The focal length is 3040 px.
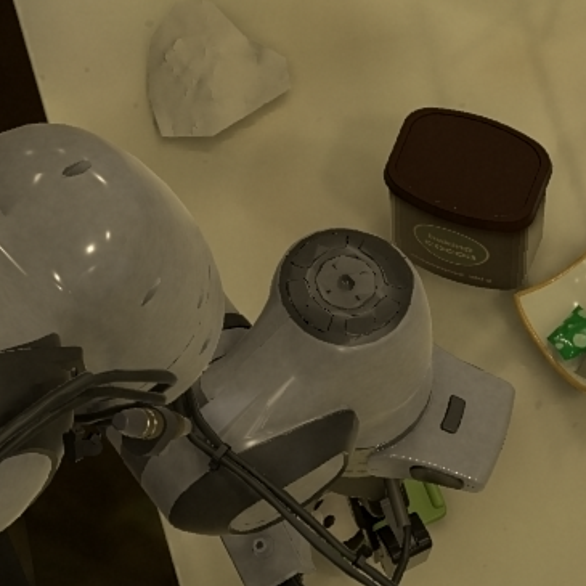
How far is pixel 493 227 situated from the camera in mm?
1853

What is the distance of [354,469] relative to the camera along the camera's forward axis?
1.681m

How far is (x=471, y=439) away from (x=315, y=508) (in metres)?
0.206

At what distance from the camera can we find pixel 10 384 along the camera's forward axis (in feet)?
3.900

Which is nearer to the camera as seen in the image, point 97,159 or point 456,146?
point 97,159

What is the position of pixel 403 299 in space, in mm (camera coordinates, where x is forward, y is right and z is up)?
(1552, 57, -3)

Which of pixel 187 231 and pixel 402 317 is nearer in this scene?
pixel 187 231

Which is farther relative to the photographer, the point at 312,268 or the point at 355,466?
the point at 355,466

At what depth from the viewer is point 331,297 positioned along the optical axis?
154.4cm

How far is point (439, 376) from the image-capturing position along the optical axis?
1.679 m

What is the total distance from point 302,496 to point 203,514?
0.203 feet

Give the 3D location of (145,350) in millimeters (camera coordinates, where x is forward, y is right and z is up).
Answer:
(1314, -64, -25)

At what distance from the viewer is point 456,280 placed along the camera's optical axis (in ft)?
6.389

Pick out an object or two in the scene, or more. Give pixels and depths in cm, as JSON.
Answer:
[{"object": "white tissue", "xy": [209, 81], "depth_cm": 198.8}]

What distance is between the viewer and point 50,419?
1.172m

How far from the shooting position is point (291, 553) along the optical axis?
167.4cm

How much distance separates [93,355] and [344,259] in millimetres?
287

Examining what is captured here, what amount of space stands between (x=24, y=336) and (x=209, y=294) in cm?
15.5
